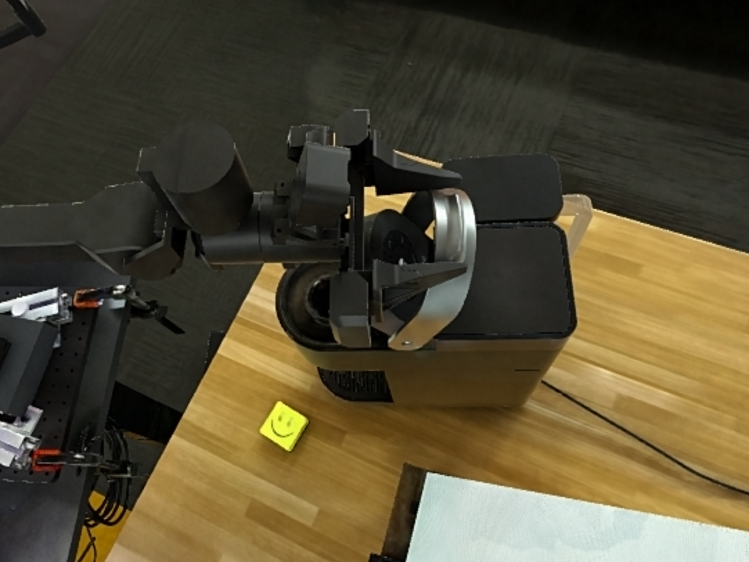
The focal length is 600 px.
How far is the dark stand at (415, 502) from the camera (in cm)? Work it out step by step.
Physical size ≈ 9.2 cm
Opposite edges: (398, 560), (425, 469)
Size in the image = √((425 - 398)² + (560 - 469)²) = 95 px
Depth = focal length × physical size / size in the image = 600 × 9.2 / 95 = 58.1 cm
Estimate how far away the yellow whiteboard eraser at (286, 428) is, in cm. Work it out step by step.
Physical size ≈ 5.5 cm
Opposite edges: (268, 416), (301, 437)
Size in the image = √((301 - 268)² + (437 - 416)²) = 39 px
Depth = focal length × physical size / size in the image = 600 × 5.5 / 39 = 84.6 cm
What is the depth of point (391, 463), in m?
0.816
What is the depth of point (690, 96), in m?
1.797
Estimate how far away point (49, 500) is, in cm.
85.9
